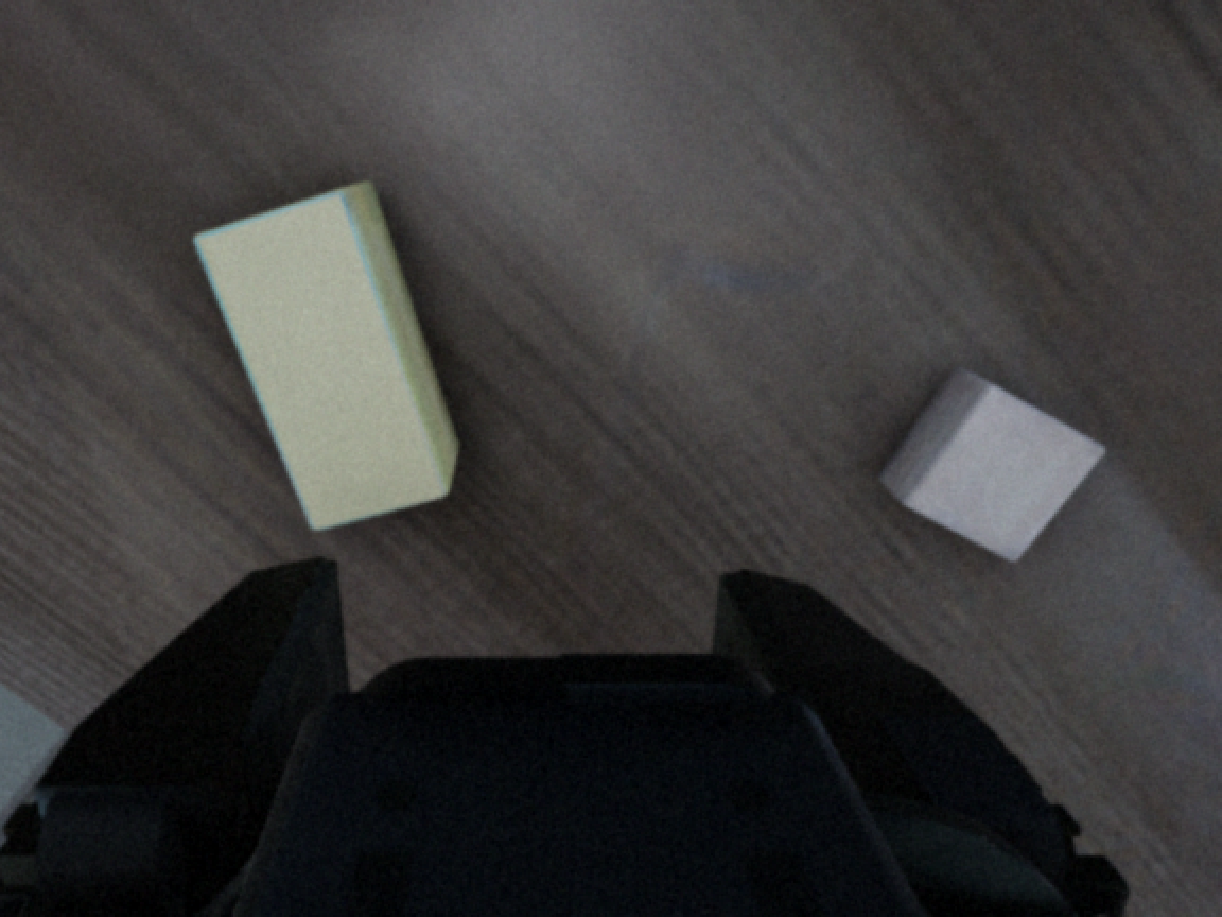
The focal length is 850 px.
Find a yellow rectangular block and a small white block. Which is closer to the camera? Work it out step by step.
Yellow rectangular block: pixel (338, 302), depth ~ 15.1 cm
Small white block: pixel (1010, 457), depth ~ 17.3 cm
Comparison: 15.1 < 17.3
Answer: yellow rectangular block
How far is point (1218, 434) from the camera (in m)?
0.19
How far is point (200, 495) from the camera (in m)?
0.20
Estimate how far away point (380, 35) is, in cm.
16.3
